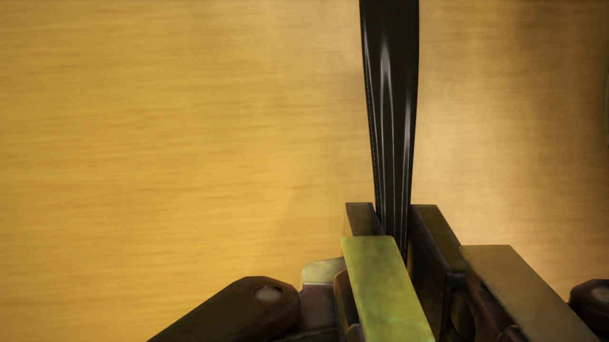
The distance between the lens and the spot at 24,61 is 22.6cm.
Weighing the spot at 308,11 against the spot at 380,3 for camera distance, the nearer is the spot at 380,3.
From the spot at 308,11 to the spot at 339,160 it is 5.3cm.
The spot at 386,147 sits 16.6cm from the camera.
Relative to the camera, the spot at 339,160 sits at a depth of 23.3cm.
